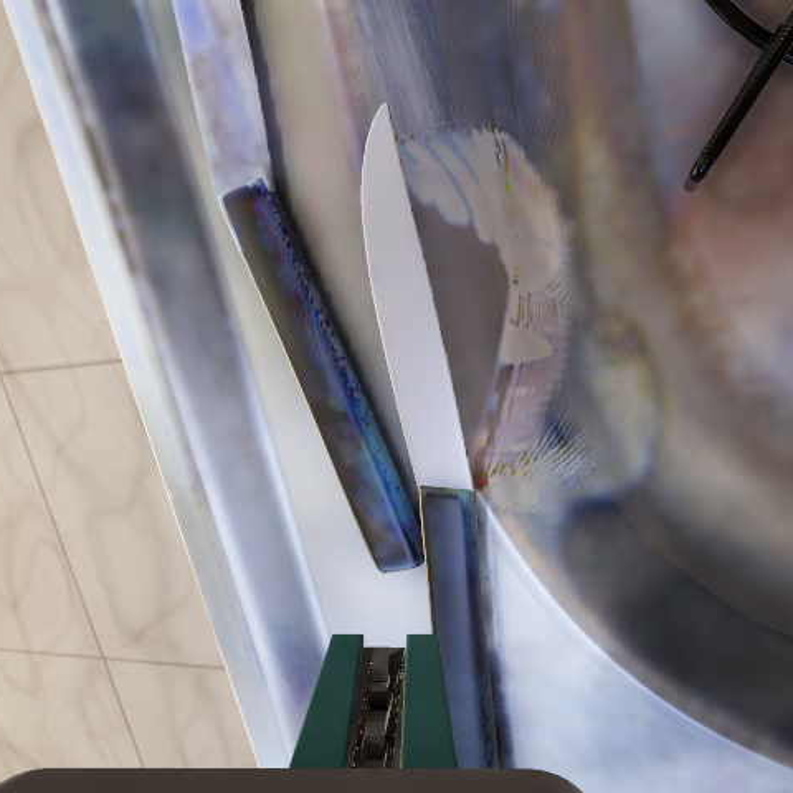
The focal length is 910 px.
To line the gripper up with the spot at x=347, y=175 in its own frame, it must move 2.7in up.
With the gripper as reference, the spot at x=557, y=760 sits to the right.
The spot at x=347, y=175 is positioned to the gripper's left.
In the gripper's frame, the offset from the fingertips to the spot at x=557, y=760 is 1.7in right, 3.7in down and 4.8in forward.
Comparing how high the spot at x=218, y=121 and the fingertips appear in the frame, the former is higher.
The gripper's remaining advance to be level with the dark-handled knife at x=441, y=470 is 4.6in.
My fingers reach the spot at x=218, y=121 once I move 1.8in left, 3.2in up and 5.0in forward.
